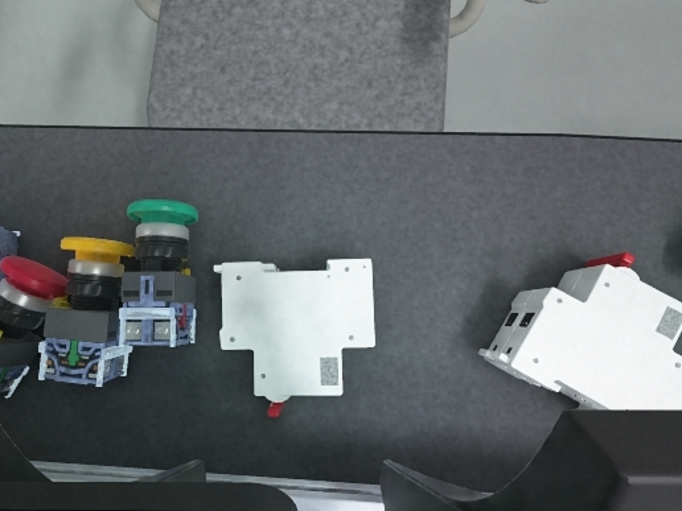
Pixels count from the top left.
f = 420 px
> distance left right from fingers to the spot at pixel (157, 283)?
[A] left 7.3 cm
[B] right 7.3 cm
[A] left 7.3 cm
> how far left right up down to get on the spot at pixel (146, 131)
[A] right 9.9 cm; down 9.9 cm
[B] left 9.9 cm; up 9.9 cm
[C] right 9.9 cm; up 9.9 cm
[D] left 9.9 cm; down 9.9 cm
[B] left 9.9 cm; up 9.9 cm
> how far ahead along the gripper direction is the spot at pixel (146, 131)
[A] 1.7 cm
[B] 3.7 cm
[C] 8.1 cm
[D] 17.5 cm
[D] 17.5 cm
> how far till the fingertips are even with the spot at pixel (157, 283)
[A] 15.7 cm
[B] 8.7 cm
[B] 8.7 cm
